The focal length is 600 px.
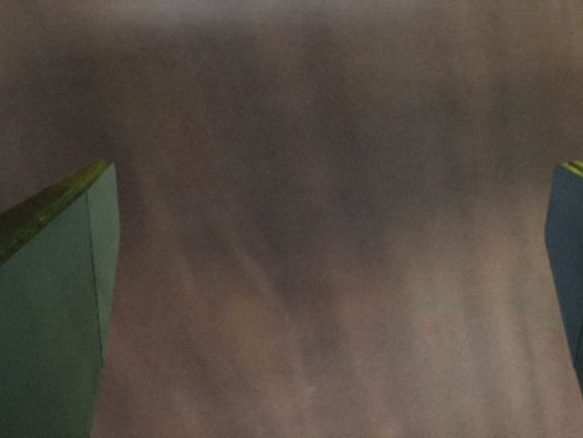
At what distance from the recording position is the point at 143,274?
273mm

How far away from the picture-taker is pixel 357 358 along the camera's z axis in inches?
11.84

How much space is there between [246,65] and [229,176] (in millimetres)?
48

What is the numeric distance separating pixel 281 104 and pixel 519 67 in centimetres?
9.5

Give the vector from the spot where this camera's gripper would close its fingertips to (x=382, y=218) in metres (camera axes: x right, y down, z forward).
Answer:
(0.034, -0.005, 0.177)

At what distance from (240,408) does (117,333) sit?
76 mm

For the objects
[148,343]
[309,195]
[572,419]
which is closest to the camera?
[309,195]

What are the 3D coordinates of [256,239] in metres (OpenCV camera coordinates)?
(-0.016, 0.009, 0.268)

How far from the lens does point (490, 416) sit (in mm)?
323

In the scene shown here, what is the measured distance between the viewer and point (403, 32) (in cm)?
23.2

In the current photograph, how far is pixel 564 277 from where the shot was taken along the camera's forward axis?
83 mm

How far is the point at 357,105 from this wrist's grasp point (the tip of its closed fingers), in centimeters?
16.3

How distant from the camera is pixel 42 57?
22.8 cm

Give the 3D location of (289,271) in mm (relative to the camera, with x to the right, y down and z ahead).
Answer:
(-1, 24, 276)

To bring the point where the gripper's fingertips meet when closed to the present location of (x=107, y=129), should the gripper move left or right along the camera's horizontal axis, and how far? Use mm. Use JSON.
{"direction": "left", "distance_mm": 82}

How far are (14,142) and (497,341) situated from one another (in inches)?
9.52

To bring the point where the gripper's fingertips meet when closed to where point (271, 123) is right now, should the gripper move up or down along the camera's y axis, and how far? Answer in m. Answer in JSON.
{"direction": "up", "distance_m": 0.044}

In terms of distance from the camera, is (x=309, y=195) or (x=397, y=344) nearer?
(x=309, y=195)

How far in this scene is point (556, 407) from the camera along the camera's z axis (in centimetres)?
32.2

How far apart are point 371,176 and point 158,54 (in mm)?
101

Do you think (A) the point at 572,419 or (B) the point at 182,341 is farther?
(A) the point at 572,419

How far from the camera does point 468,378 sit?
1.017ft

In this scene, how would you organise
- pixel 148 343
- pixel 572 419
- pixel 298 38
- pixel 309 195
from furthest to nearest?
pixel 572 419, pixel 148 343, pixel 309 195, pixel 298 38

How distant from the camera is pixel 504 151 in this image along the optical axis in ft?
0.839

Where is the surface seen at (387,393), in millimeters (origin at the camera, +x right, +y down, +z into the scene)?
(50, 91, 312)

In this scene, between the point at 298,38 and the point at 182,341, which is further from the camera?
the point at 182,341

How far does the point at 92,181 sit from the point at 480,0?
0.197 meters
